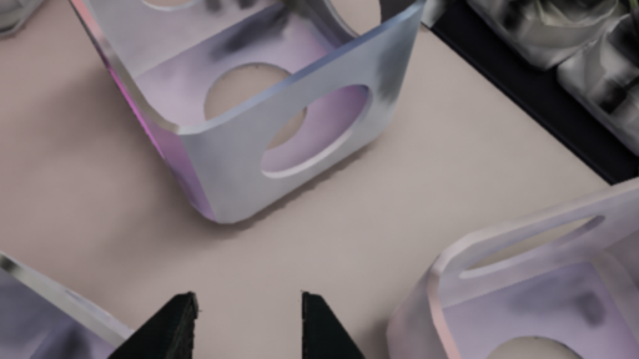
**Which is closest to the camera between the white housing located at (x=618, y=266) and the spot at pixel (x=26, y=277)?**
spot at pixel (x=26, y=277)

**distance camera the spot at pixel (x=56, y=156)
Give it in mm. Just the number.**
204

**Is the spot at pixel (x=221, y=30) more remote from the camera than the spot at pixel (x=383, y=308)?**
Yes.

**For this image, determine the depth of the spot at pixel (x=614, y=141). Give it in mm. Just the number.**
208

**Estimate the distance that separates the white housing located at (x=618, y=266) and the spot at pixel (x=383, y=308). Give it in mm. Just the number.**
74

